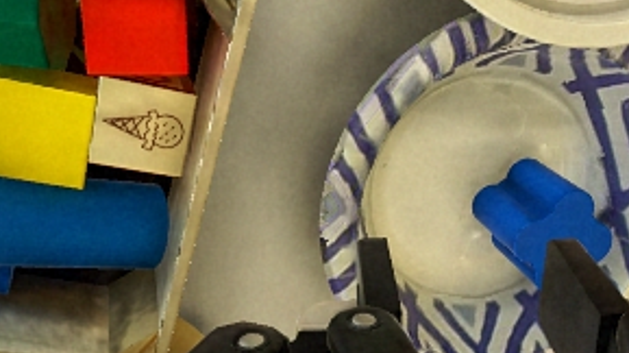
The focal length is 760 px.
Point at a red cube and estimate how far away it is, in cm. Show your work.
Pixel: (131, 18)
Edges: (82, 18), (186, 18)
Apparent span = 186 - 82 = 104 px
Actual span ≈ 2.9 cm
Distance from the camera = focal length · actual span / apparent span = 760 · 2.9 / 104 = 21.2 cm
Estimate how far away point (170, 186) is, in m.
0.282
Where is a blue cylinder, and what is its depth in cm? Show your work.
Pixel: (11, 238)
Edges: (61, 267), (63, 187)
Apparent span = √((63 - 61)² + (267 - 187)²) = 80 px
Actual span ≈ 2.5 cm
Distance from the camera = focal length · actual span / apparent span = 760 · 2.5 / 80 = 23.8 cm
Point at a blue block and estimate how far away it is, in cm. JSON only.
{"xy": [527, 190], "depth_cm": 30.3}
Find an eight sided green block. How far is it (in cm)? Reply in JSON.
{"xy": [7, 14], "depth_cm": 20.4}
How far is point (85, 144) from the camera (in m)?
0.229
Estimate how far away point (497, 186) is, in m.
0.317
